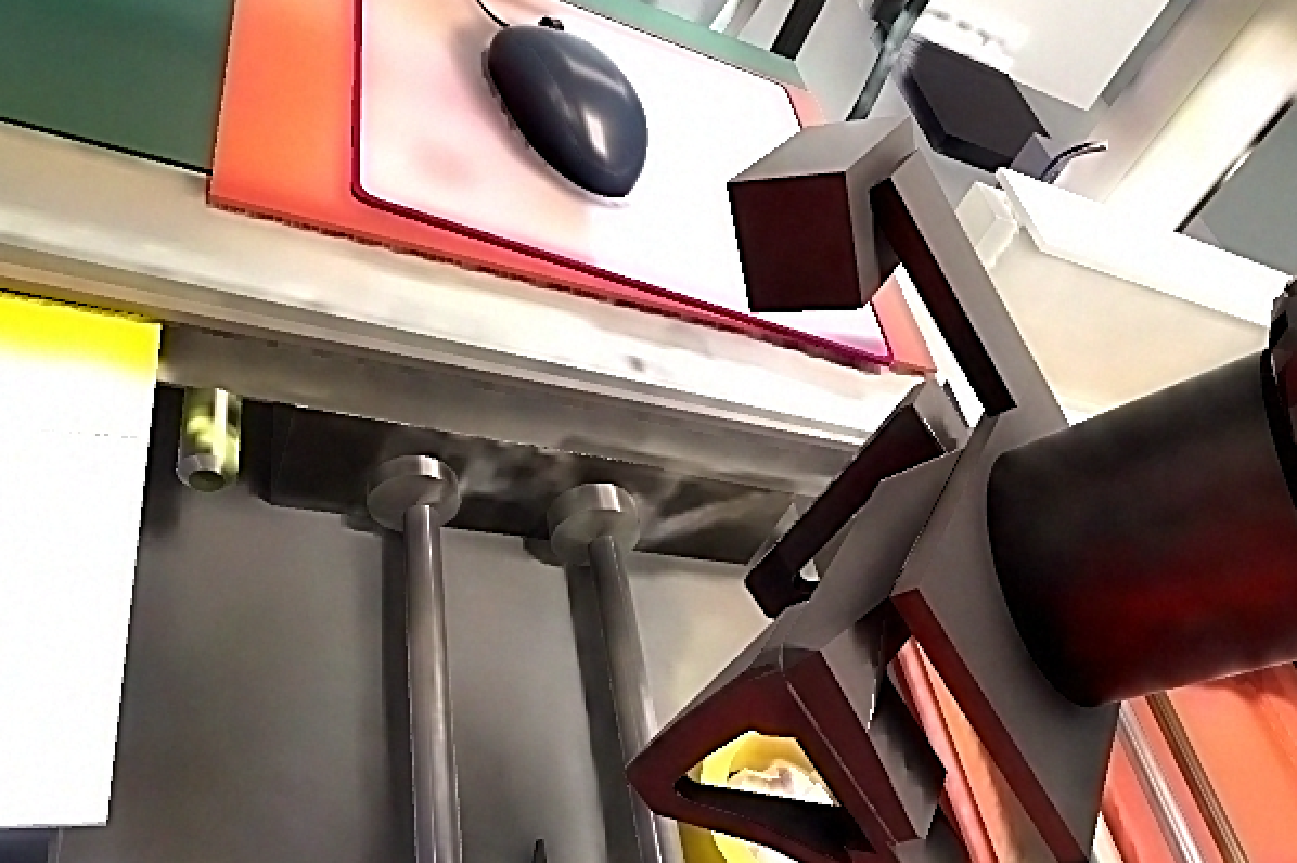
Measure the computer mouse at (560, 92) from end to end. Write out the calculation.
Real size ≈ 10.0 cm
Edge pixels: (499, 30), (641, 173)
Apparent size = √((641 − 499)² + (173 − 30)²) = 202 px
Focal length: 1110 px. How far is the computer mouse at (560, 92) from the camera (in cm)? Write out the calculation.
Depth = focal length × real size / apparent size = 1110 × 10.0 / 202 = 55.0 cm
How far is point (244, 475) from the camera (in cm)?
48.0
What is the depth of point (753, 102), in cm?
66.0
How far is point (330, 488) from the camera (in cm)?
47.7
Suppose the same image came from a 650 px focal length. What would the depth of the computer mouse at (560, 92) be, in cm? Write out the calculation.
Depth = focal length × real size / apparent size = 650 × 10.0 / 202 = 32.2 cm
